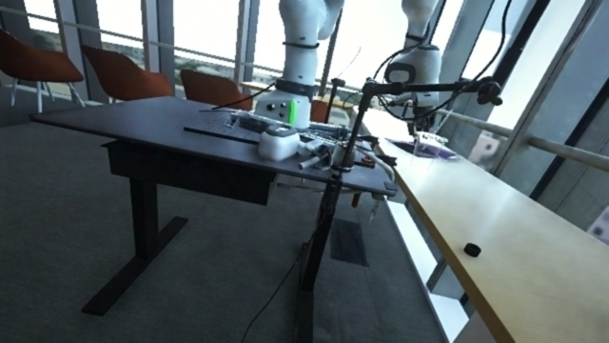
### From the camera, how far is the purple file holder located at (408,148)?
approximately 1.097 m

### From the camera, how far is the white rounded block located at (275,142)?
approximately 0.583 m

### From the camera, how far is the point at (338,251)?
approximately 1.441 m

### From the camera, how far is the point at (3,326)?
approximately 0.775 m

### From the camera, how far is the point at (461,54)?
approximately 1.685 m

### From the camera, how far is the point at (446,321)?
approximately 1.110 m

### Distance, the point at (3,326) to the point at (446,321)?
approximately 1.737 m

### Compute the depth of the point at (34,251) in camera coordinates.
approximately 1.041 m

